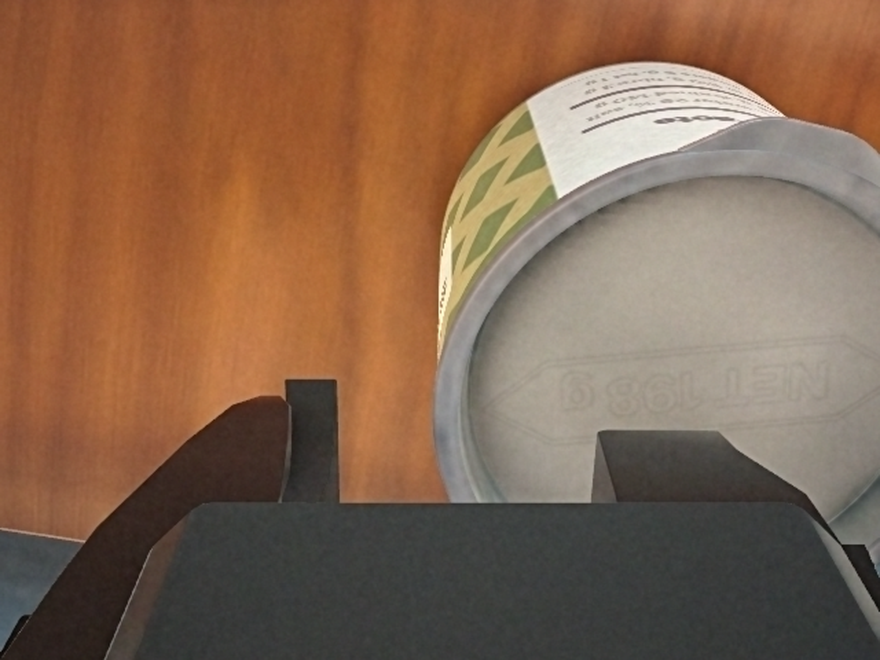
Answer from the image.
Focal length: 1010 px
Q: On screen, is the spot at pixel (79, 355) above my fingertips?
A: Yes.
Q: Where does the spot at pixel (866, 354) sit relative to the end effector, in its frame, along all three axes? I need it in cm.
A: Head 5.0 cm right, 0.6 cm up and 1.5 cm forward.
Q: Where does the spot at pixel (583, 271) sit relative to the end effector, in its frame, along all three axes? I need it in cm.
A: Head 1.5 cm right, 1.7 cm up and 1.4 cm forward.
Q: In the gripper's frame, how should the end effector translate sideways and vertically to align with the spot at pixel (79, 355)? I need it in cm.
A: The sideways and vertical offset from the gripper's axis to the spot at pixel (79, 355) is 6.6 cm left and 1.8 cm down.
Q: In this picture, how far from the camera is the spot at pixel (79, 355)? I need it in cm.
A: Its depth is about 17.9 cm.
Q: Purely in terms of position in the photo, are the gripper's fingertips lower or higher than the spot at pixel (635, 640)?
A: The gripper's fingertips are higher in the photo.
